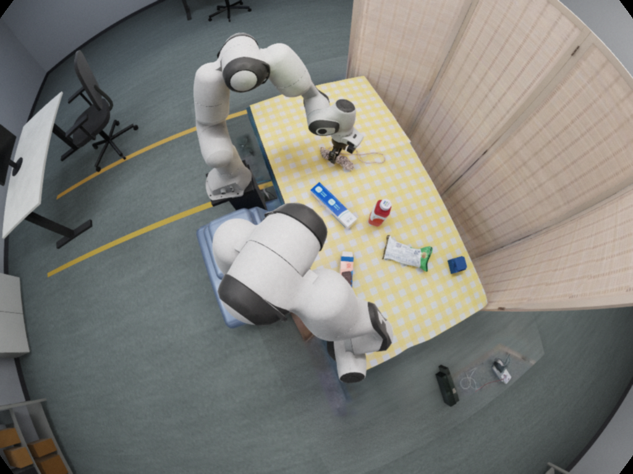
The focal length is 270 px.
The red bottle at (376, 218) appears at a camera distance of 1.041 m.
The spot at pixel (342, 218) appears at a camera distance of 1.091 m.
The black rectangular block at (447, 395) appears at a camera distance of 1.476 m.
The spot at pixel (579, 154) appears at a camera distance of 0.634 m.
The spot at pixel (586, 184) appears at a camera distance of 0.656 m.
The spot at pixel (467, 215) appears at a camera distance of 1.530 m.
